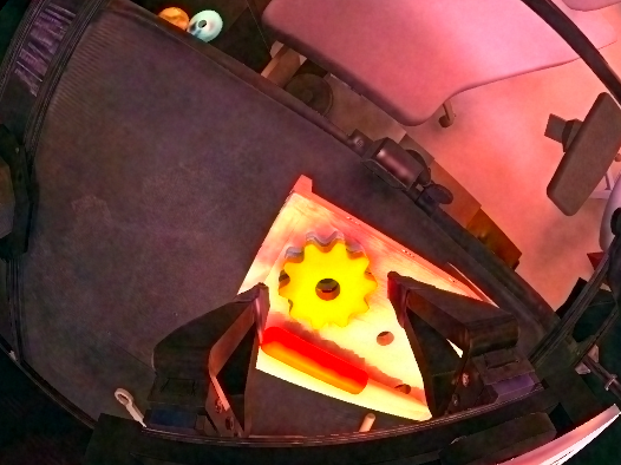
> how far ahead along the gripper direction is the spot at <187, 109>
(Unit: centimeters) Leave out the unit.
16.8
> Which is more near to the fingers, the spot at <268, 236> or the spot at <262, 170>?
spot at <268, 236>
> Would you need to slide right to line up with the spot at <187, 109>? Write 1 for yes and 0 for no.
0
